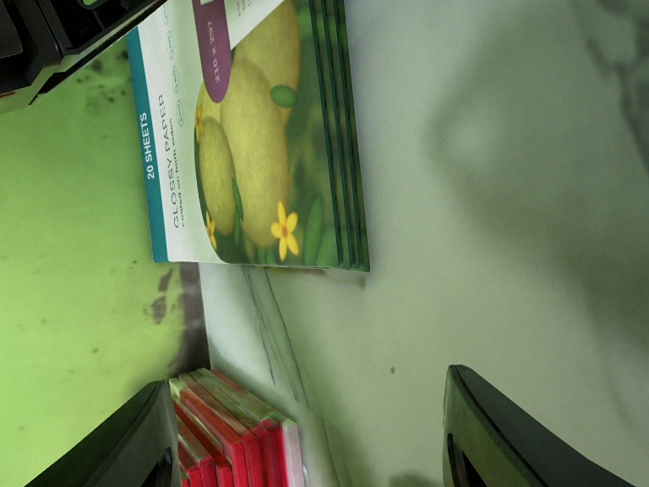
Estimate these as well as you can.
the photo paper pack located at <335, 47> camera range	238 mm
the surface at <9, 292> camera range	450 mm
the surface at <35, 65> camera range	160 mm
